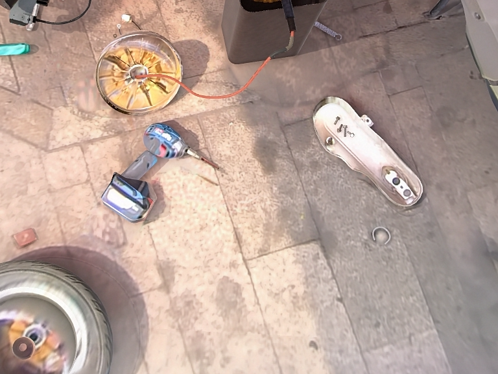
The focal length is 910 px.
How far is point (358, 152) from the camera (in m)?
2.36
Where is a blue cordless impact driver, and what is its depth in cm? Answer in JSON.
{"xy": [121, 187], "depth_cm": 218.6}
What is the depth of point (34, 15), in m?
2.33
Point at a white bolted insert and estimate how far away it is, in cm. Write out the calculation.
Pixel: (403, 191)
Opposite edges: (383, 166), (407, 199)
Size in pixels = √((407 − 383)² + (199 − 166)²) = 41 px
True size ≈ 10.3 cm
Depth = focal length × true size ÷ size in pixels = 910 × 10.3 ÷ 41 = 228.6 cm
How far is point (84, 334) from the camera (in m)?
2.07
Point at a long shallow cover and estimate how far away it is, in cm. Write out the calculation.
Pixel: (364, 143)
Opposite edges: (314, 107), (422, 192)
Size in pixels = √((422 − 314)² + (192 − 107)²) = 137 px
True size ≈ 35.3 cm
Depth = focal length × true size ÷ size in pixels = 910 × 35.3 ÷ 137 = 234.5 cm
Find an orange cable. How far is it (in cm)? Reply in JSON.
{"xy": [264, 63], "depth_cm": 204.9}
